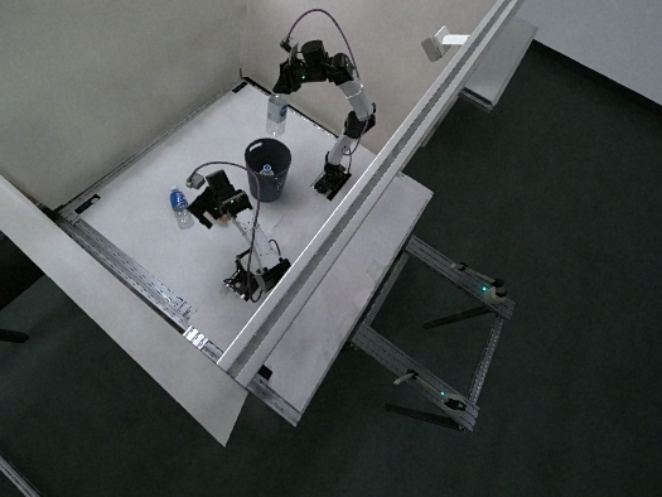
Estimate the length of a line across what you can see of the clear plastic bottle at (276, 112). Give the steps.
Physical size ≈ 16.8 cm
Edges: (275, 137), (278, 93)
Apparent size = √((278 − 275)² + (137 − 93)²) = 44 px
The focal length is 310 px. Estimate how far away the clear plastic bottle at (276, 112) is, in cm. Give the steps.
Distance = focal length × physical size ÷ apparent size = 310 × 16.8 ÷ 44 = 118.4 cm
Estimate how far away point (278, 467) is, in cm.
162.1
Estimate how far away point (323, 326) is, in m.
1.22
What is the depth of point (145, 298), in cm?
125.1
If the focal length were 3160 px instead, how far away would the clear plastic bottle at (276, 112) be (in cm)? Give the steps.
Distance = focal length × physical size ÷ apparent size = 3160 × 16.8 ÷ 44 = 1206.5 cm
